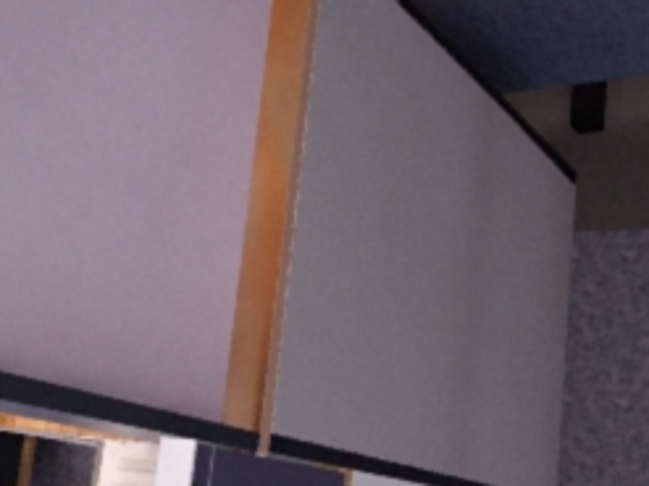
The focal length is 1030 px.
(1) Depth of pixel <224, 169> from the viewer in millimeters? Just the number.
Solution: 659
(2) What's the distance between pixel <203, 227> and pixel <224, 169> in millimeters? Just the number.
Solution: 45
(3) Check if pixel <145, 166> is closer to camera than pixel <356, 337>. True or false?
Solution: True
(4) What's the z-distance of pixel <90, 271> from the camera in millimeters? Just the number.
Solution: 543
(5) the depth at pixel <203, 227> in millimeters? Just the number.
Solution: 636
